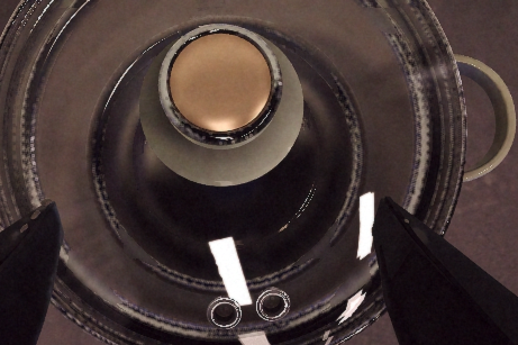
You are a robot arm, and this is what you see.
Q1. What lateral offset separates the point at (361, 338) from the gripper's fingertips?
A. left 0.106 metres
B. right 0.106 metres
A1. B

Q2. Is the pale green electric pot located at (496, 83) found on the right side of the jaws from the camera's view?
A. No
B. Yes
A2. B

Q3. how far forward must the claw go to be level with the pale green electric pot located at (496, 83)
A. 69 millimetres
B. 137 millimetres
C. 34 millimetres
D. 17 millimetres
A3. B

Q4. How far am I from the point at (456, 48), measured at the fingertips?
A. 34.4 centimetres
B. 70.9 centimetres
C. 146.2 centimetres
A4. A

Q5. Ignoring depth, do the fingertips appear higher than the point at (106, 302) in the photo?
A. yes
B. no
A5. A

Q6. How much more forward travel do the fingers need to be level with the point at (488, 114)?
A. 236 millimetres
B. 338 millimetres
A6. A

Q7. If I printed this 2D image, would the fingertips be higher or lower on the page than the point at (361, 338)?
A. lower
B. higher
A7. B

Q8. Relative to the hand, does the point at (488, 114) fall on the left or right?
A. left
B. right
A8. B

